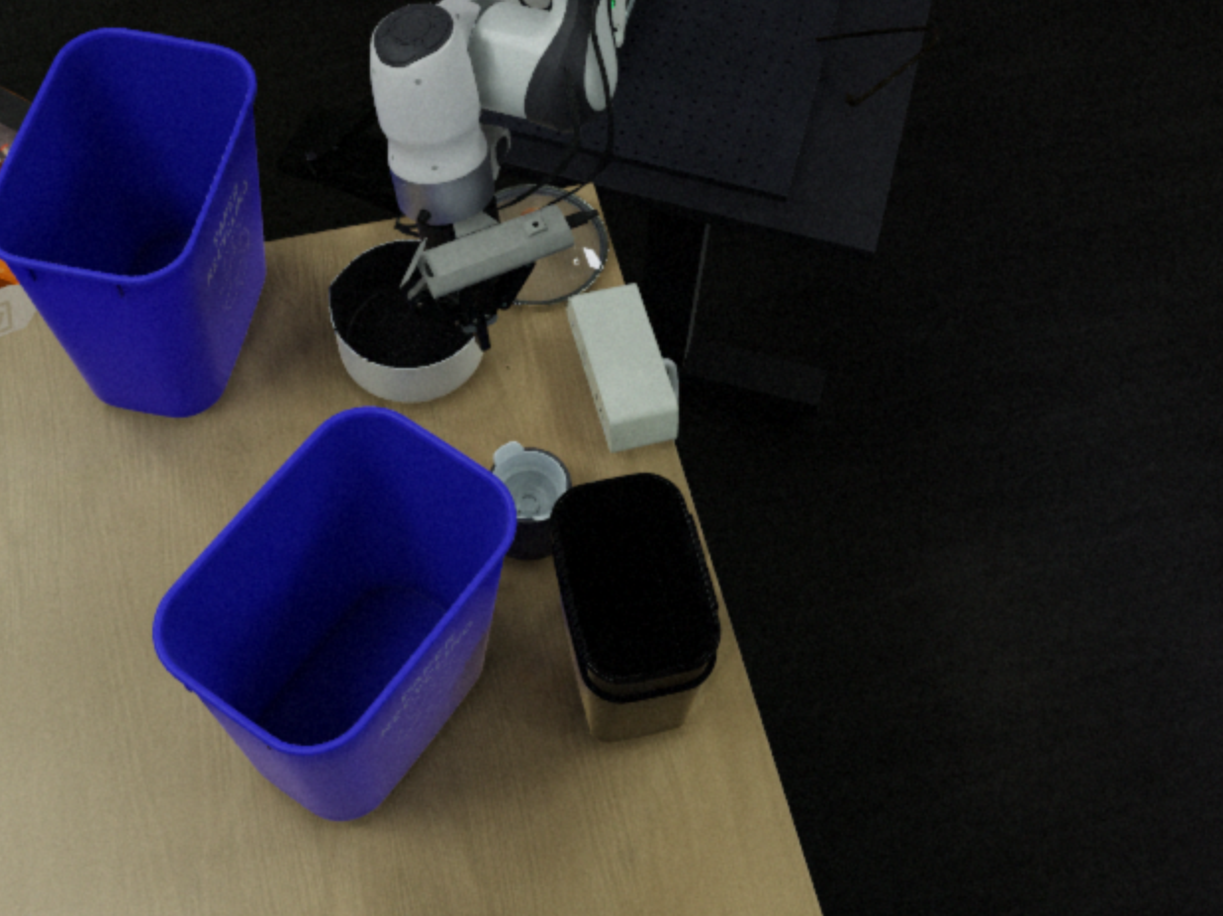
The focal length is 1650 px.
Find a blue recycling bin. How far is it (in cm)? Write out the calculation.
Location: (260, 622)
Edge pixels: (236, 743), (469, 459)
Size in pixels = sqrt((469 - 236)^2 + (743 - 459)^2) = 367 px
True size ≈ 30.4 cm
Depth = focal length * true size / size in pixels = 1650 * 30.4 / 367 = 136.7 cm
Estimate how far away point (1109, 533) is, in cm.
257.7
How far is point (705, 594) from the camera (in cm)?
146.6
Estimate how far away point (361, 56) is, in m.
2.98
